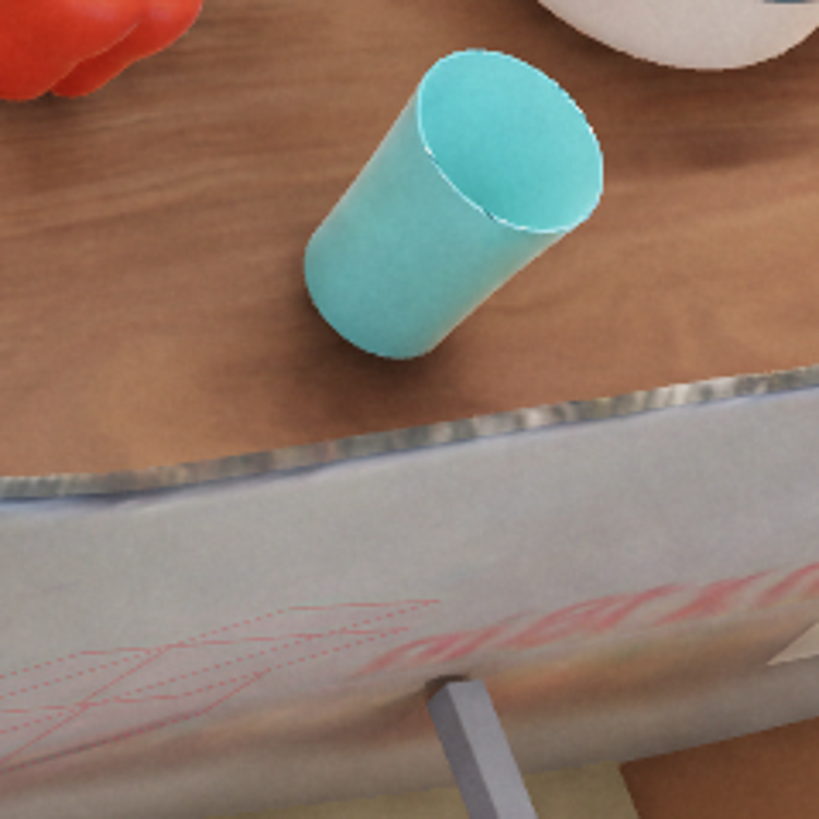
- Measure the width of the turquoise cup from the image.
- ~0.04 m
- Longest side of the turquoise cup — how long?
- ~0.08 m
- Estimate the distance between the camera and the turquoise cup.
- ~1.32 m
